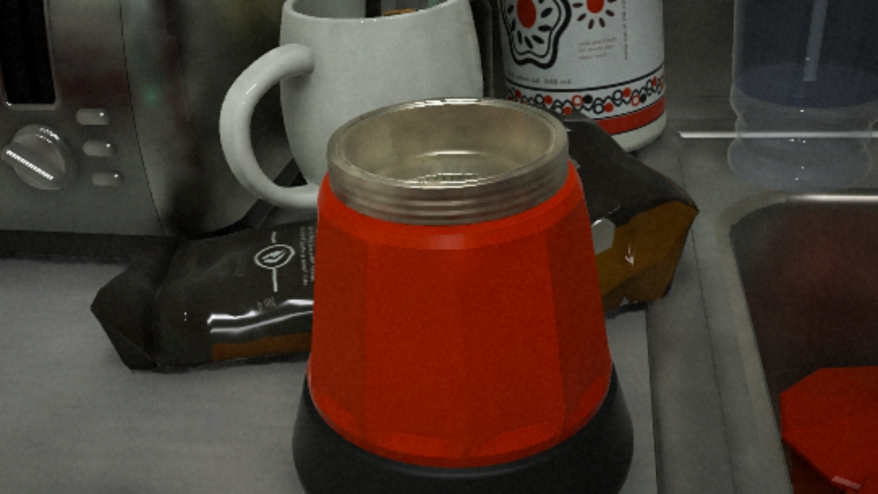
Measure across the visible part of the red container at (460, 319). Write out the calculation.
True size ≈ 8.8 cm
Edges: (313, 319), (604, 319)
Apparent size = 604 − 313 = 291 px
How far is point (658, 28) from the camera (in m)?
0.505
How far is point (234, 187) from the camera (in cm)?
44.8
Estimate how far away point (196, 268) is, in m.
0.415
